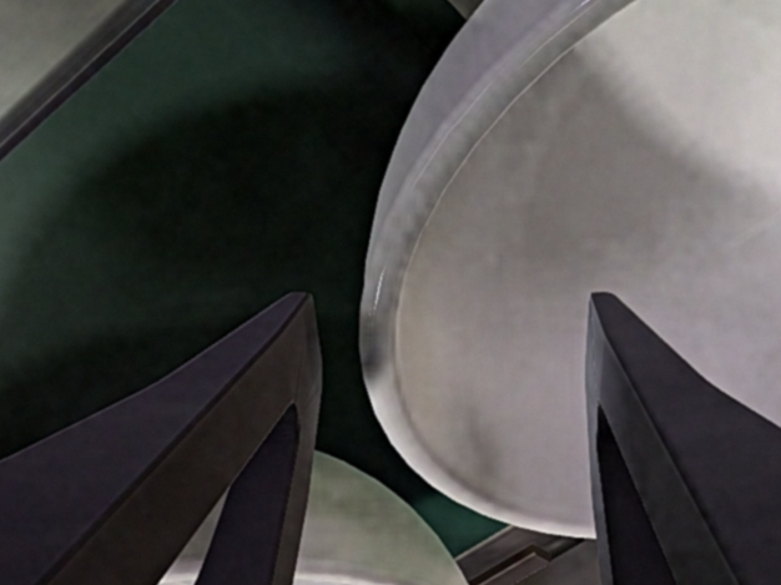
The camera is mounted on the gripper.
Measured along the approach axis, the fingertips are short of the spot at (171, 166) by three centimetres.
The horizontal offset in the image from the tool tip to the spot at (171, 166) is five centimetres to the left.
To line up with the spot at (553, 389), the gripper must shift right.
